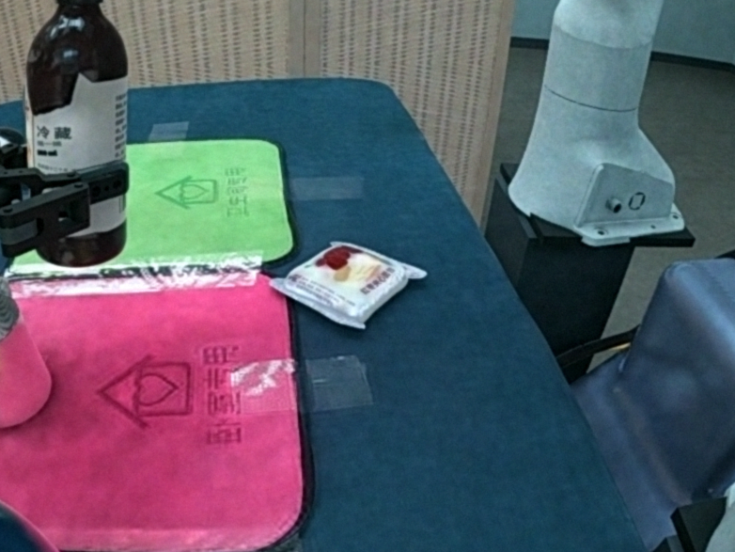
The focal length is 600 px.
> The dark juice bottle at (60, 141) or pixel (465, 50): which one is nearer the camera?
The dark juice bottle at (60, 141).
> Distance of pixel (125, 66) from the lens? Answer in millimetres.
333 mm.
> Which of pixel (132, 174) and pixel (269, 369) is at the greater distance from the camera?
Pixel (132, 174).
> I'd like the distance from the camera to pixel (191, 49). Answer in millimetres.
1211 mm.
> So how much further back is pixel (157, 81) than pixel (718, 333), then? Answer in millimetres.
762 mm.
